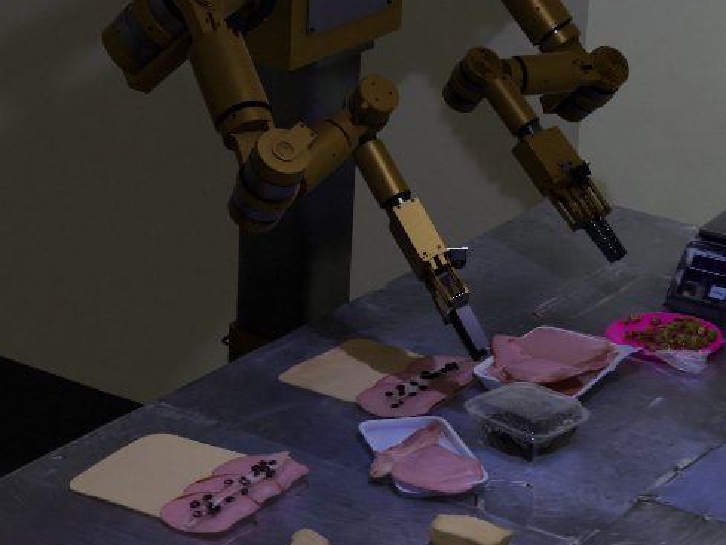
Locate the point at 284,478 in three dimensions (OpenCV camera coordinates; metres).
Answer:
(-0.105, 0.275, 3.598)

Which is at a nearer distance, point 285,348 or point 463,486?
point 463,486

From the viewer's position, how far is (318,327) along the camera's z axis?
412.5 cm

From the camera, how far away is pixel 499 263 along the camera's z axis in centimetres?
440.9

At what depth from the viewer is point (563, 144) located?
4290 millimetres

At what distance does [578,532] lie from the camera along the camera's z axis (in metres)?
3.522

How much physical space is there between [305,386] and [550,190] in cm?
58.7

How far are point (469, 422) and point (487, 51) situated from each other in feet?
2.522

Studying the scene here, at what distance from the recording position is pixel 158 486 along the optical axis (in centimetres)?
358.3

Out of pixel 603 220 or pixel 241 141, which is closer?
pixel 241 141

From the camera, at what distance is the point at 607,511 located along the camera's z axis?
141.04 inches

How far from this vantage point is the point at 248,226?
3686 mm

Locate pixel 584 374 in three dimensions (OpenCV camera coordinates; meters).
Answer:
(0.325, 0.151, 3.977)

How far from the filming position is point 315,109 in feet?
13.865

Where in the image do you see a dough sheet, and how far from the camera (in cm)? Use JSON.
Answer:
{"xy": [138, 475], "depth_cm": 360.9}

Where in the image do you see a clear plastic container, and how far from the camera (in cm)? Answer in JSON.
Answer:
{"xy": [547, 428], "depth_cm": 368.6}

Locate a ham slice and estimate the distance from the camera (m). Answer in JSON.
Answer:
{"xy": [529, 367], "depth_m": 3.929}

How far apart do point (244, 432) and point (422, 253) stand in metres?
0.355

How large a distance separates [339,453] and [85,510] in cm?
38.6

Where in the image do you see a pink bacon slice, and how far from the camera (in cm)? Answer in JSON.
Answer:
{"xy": [409, 444], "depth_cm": 373.4}

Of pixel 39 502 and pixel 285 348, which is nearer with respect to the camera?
pixel 39 502
